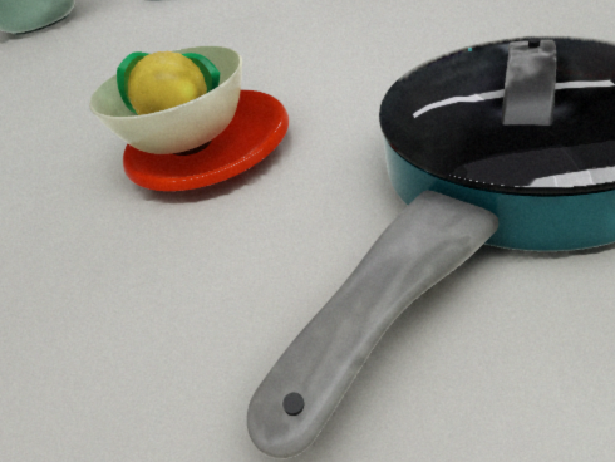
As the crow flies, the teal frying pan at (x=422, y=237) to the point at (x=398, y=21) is 10.0 inches.
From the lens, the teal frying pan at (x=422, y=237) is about 5.7 inches away.
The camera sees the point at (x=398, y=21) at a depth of 13.4 inches.
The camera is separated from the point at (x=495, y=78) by 6.9 inches.
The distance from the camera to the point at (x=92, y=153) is 11.0 inches.
